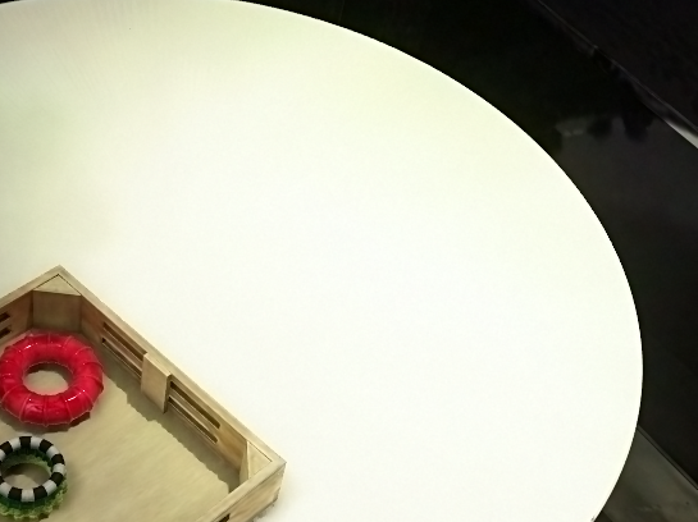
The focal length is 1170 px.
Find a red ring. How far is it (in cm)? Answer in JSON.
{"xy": [10, 393], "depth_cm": 98.1}
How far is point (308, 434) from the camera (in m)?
1.018
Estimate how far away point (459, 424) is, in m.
1.042
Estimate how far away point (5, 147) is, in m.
1.227
